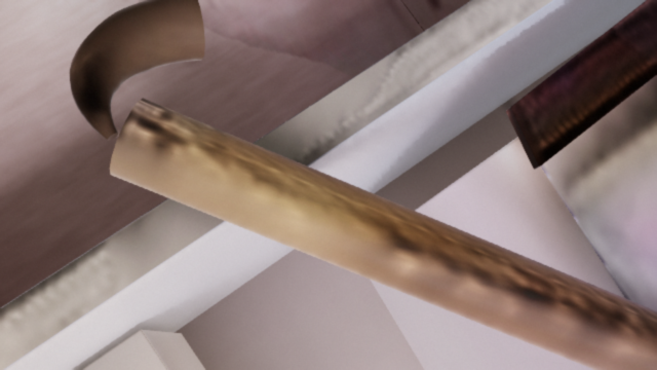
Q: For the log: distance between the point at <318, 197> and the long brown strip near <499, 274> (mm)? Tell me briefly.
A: Approximately 64 mm.
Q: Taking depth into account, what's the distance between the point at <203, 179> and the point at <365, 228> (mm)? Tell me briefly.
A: Roughly 54 mm.
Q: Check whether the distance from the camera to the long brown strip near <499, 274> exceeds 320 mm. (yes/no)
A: no
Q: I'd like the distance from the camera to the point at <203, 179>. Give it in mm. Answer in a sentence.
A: The camera is 240 mm from the point at <203, 179>.
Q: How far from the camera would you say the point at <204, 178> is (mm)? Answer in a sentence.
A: It's roughly 240 mm from the lens.
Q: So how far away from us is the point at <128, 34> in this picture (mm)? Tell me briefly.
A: Roughly 246 mm from the viewpoint.
